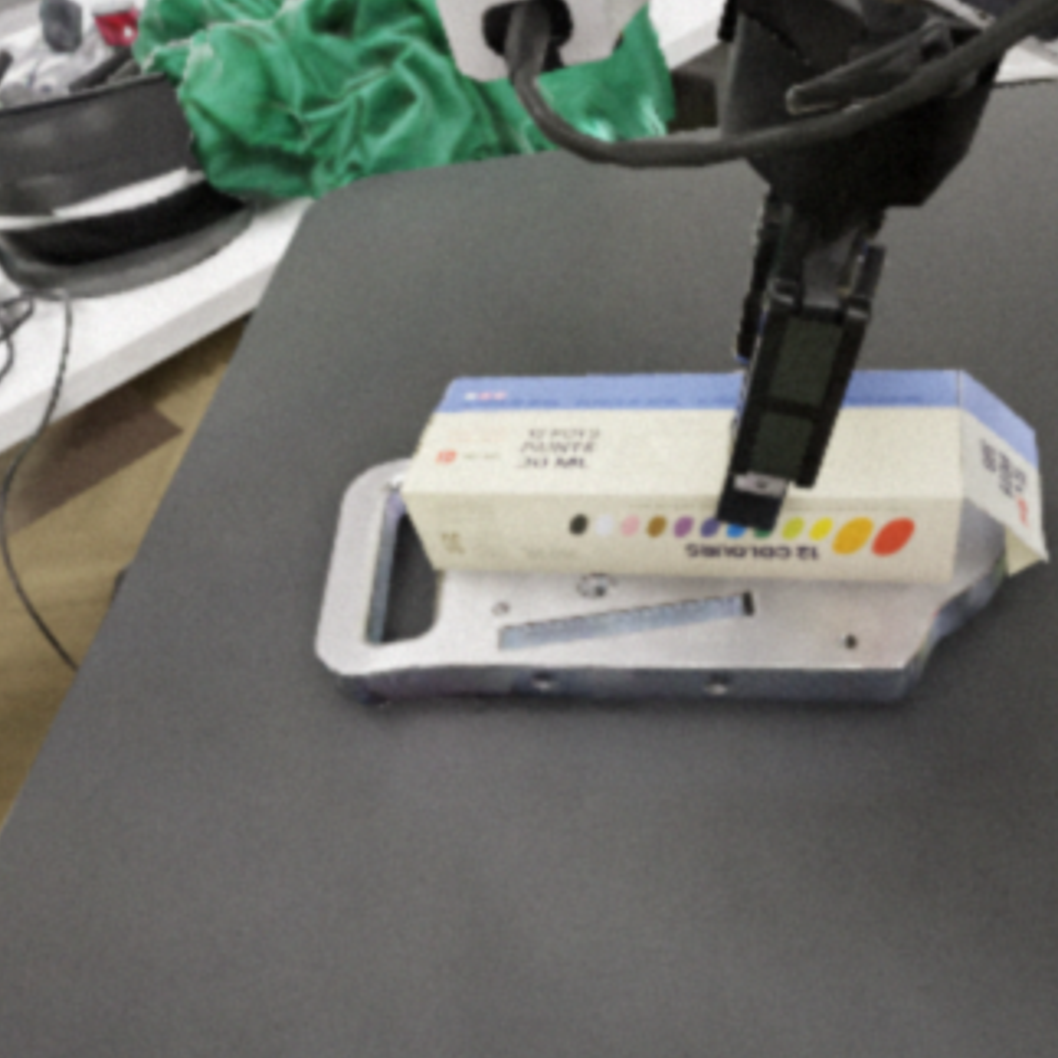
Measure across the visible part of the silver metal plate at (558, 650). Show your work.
True size ≈ 26.6 cm
Edge pixels: (328, 581), (1002, 581)
Size in the image = 1002 − 328 = 674 px
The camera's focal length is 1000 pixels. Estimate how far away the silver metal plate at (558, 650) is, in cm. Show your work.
Depth = focal length × true size ÷ size in the image = 1000 × 26.6 ÷ 674 = 39.5 cm
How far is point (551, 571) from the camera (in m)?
0.400
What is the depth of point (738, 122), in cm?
27.6
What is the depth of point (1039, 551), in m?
0.347
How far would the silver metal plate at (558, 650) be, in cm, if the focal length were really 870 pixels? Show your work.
Depth = focal length × true size ÷ size in the image = 870 × 26.6 ÷ 674 = 34.3 cm
